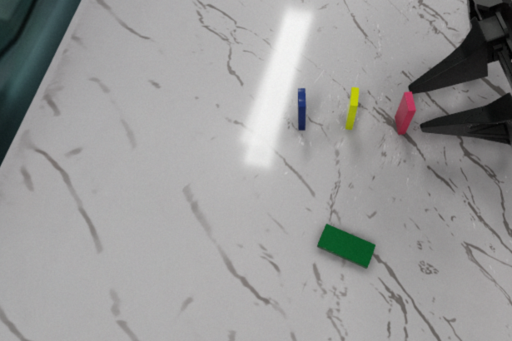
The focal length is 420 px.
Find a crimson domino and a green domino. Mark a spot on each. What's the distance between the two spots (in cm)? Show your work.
Crimson domino: pixel (407, 114), depth ≈ 36.4 cm
Green domino: pixel (347, 242), depth ≈ 34.3 cm
Offset in the image plane ≈ 11.9 cm
Depth offset = 36.4 - 34.3 = 2.1 cm
Straight-line distance = √(offset in the image plane² + depth offset²) = √(11.9² + 2.1²) = 12.1 cm
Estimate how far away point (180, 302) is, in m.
0.330
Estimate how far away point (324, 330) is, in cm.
31.8
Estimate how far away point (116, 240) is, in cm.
35.5
